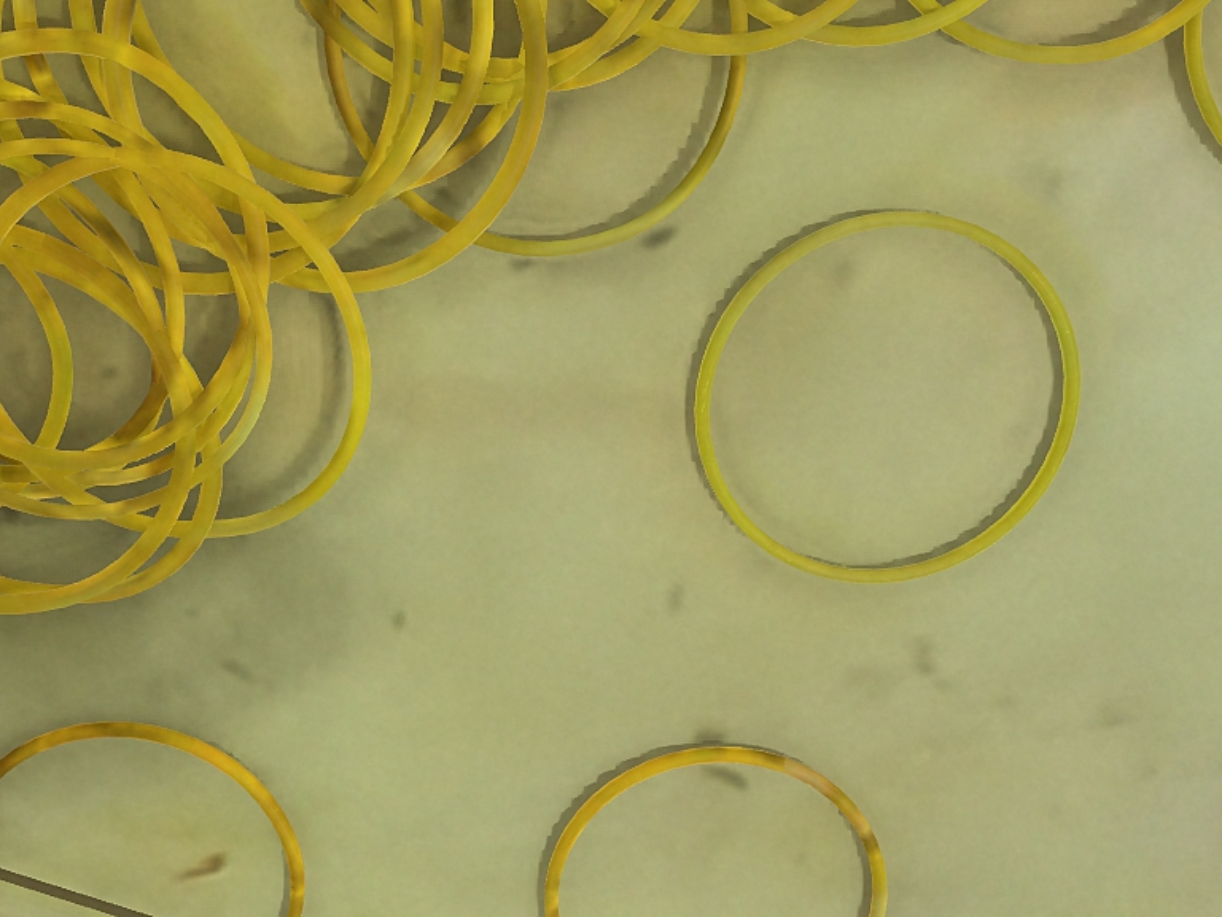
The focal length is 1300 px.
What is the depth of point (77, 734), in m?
0.168
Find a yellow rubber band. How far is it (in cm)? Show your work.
Position in the image: (727, 322)
Edge pixels: (747, 537), (1026, 258)
Size in pixels = √((1026 - 747)² + (537 - 258)²) = 395 px
Real size ≈ 4.7 cm
Distance from the camera = focal length · real size / size in pixels = 1300 · 4.7 / 395 = 15.5 cm
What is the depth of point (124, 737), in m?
0.169
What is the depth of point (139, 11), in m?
0.142
